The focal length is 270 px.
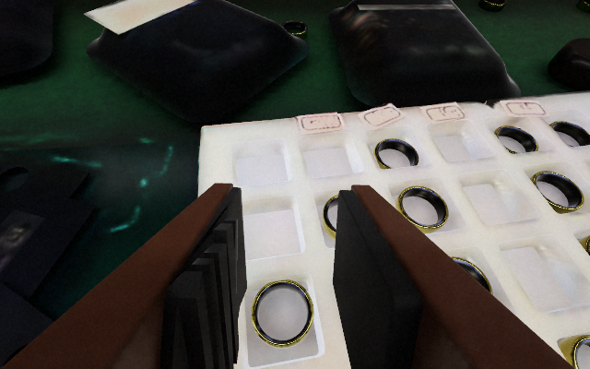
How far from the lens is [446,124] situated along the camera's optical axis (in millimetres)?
156

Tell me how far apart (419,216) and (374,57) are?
11.1cm

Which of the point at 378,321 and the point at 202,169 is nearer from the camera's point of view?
the point at 378,321

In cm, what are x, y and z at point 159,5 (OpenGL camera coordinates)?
(-10.0, 13.3, -20.4)

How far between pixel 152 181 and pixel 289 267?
9.3cm

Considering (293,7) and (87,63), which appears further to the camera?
(293,7)

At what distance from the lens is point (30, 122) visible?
0.174 m

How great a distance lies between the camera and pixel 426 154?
141 mm

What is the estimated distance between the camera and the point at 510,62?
22.7 cm

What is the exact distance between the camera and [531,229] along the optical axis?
0.119 m

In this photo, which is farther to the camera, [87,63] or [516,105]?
[87,63]

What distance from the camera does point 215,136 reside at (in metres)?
0.144

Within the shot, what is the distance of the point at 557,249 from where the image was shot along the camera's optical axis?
117 millimetres

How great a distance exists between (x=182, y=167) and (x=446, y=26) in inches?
8.15

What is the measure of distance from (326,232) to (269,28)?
0.151 meters

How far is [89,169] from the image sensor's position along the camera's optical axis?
0.153m

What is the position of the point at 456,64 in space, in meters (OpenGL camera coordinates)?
(0.104, 0.077, -0.176)
